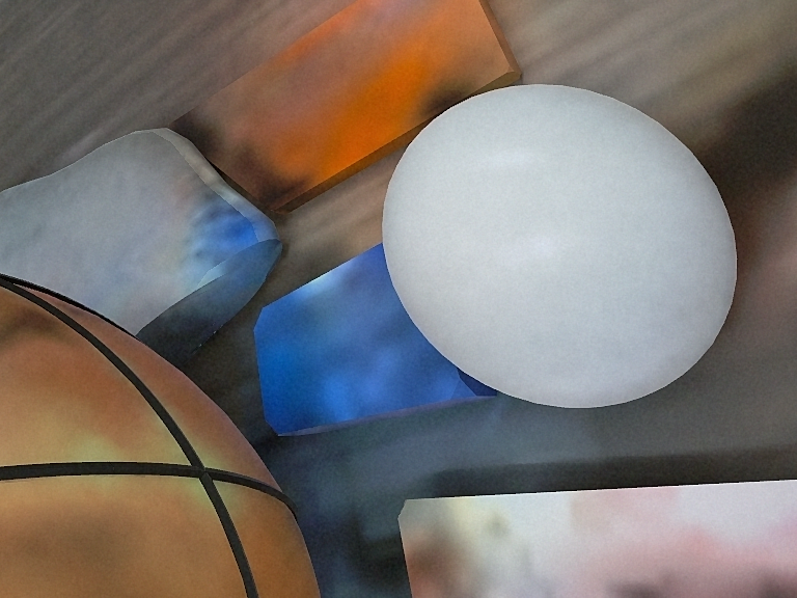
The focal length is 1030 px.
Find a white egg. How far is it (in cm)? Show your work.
Pixel: (503, 247)
Edges: (393, 172), (725, 319)
Size in the image = sqrt((725 - 393)^2 + (319 - 172)^2) = 363 px
Physical size: about 4.9 cm
Distance from the camera = focal length * physical size / size in the image = 1030 * 4.9 / 363 = 13.9 cm
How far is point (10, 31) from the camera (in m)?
0.316
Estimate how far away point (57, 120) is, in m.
0.291
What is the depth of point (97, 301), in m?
0.229
